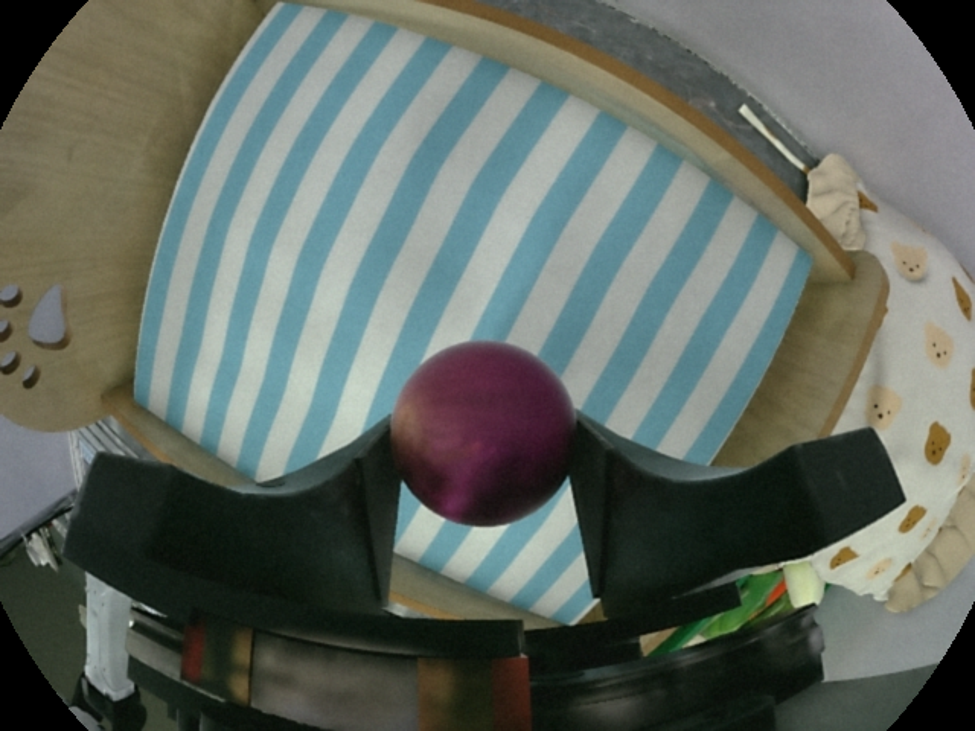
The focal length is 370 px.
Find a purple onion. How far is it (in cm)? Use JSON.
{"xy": [463, 439], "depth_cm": 10.1}
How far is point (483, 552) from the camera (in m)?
0.245
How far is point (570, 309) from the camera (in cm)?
20.9
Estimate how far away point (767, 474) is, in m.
0.035
